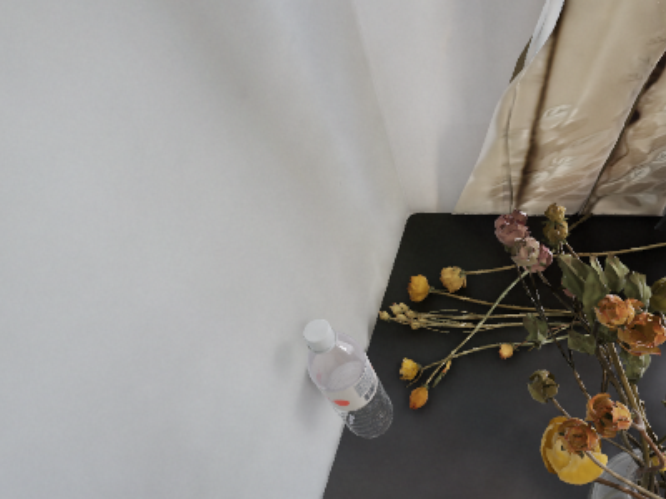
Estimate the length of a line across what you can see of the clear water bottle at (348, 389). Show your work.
Physical size: about 6.0 cm
Endpoints: (329, 402), (375, 372)
Apparent size = sqrt((375 - 329)^2 + (402 - 372)^2) = 55 px
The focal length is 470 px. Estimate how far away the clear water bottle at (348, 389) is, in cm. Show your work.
Depth = focal length * physical size / apparent size = 470 * 6.0 / 55 = 51.3 cm
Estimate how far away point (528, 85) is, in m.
0.520
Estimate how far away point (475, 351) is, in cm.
64.7
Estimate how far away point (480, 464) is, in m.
0.553
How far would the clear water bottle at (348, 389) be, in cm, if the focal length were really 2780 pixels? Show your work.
Depth = focal length * physical size / apparent size = 2780 * 6.0 / 55 = 303.3 cm
